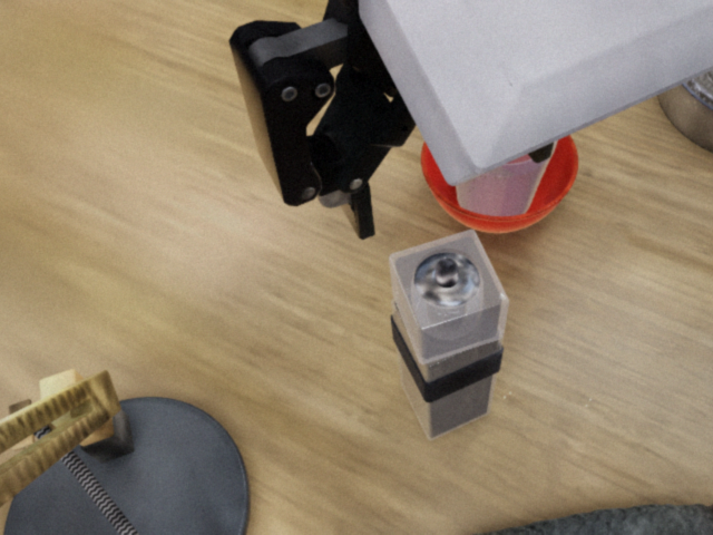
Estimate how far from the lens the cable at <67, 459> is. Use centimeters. around 35.3 cm
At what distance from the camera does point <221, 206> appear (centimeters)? around 55.8 cm
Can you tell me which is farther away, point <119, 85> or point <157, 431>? point <119, 85>
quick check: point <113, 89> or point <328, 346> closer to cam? point <328, 346>
